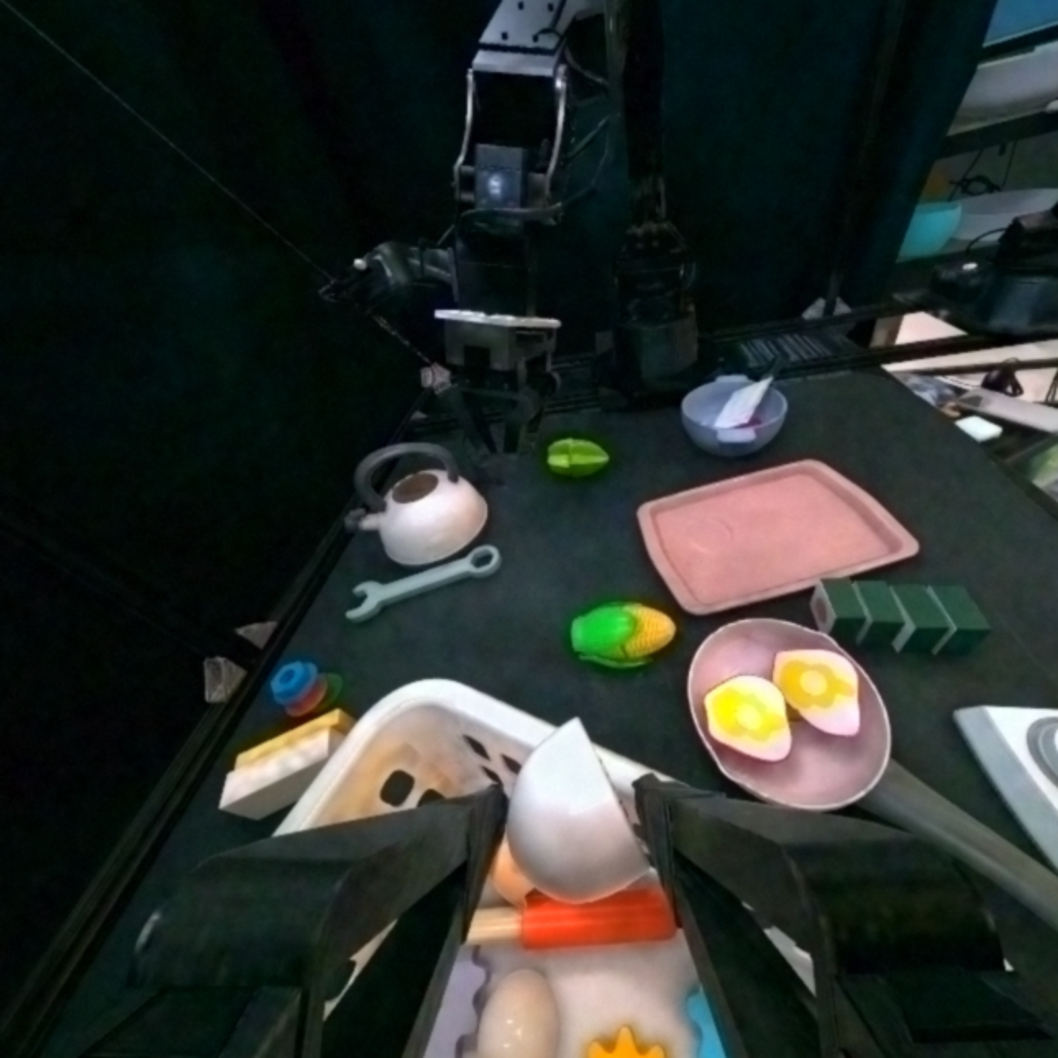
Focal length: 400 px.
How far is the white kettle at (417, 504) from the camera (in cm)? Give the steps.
Physical span ≈ 14.2 cm
Edge pixels: (357, 466), (477, 541)
Span in pixels = √((477 − 357)² + (541 − 466)²) = 142 px
Depth = focal length × physical span ÷ span in pixels = 400 × 14.2 ÷ 142 = 40.0 cm
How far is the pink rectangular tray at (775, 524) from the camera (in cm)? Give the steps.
Physical span ≈ 22.5 cm
Edge pixels: (654, 564), (879, 503)
Span in pixels = √((879 − 654)² + (564 − 503)²) = 233 px
Depth = focal length × physical span ÷ span in pixels = 400 × 22.5 ÷ 233 = 38.6 cm
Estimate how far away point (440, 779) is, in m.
0.24
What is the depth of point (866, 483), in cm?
42.0
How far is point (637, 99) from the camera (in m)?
0.44
